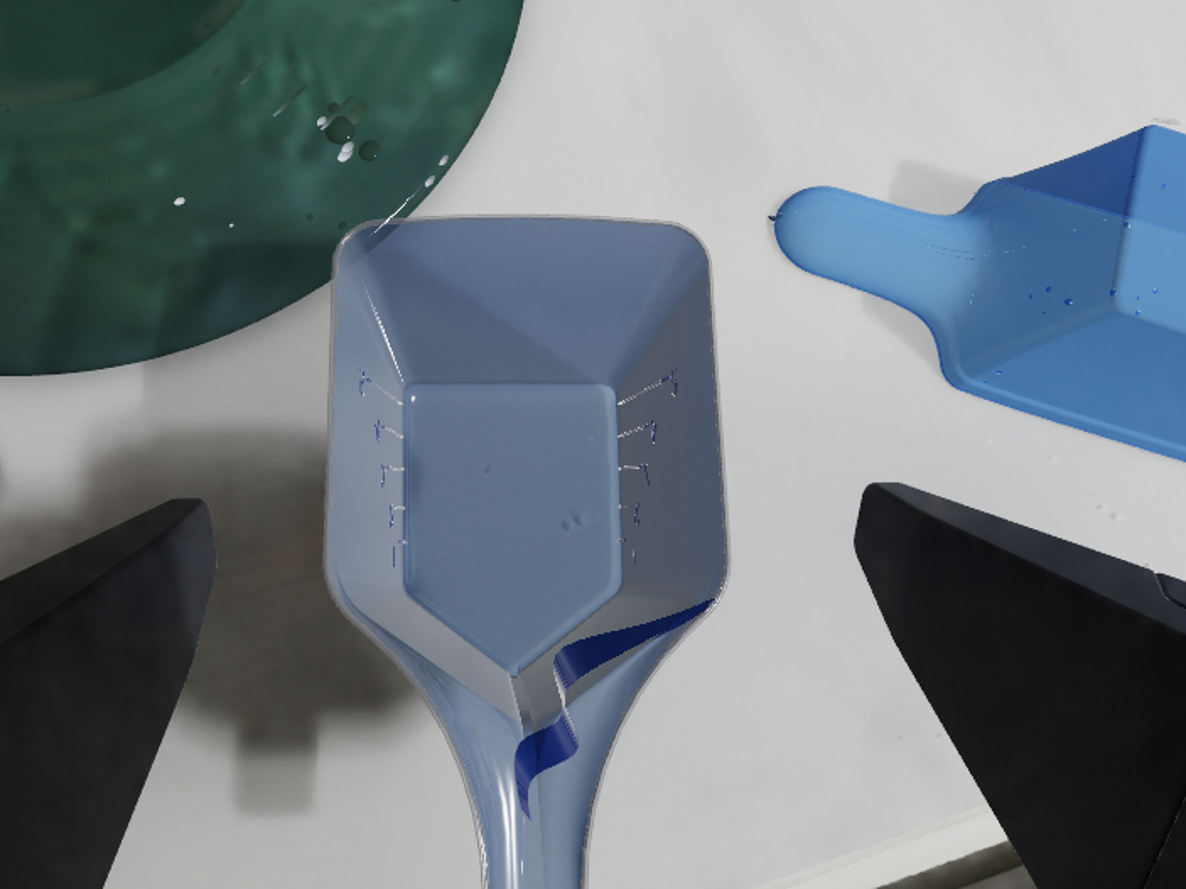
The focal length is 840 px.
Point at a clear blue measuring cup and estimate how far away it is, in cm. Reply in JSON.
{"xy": [471, 506], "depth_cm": 20.1}
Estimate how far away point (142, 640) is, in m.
0.088
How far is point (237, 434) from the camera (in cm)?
20.2
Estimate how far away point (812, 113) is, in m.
0.225
